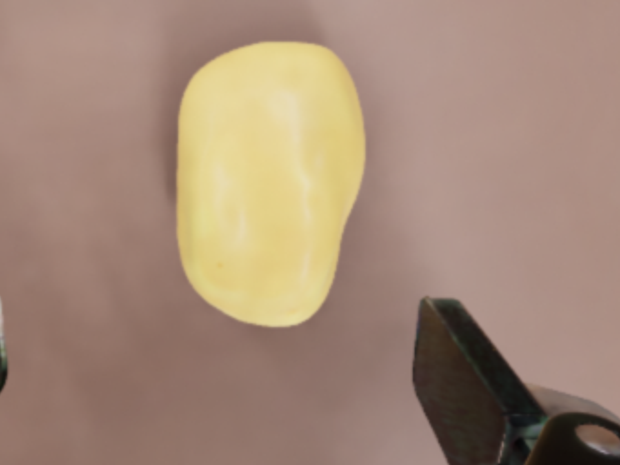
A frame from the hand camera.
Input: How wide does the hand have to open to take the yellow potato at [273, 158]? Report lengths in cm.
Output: Somewhere near 5.5 cm.
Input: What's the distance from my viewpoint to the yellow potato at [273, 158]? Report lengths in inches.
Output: 5.8 in or so.
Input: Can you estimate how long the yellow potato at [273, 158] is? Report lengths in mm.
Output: Looks like 85 mm.
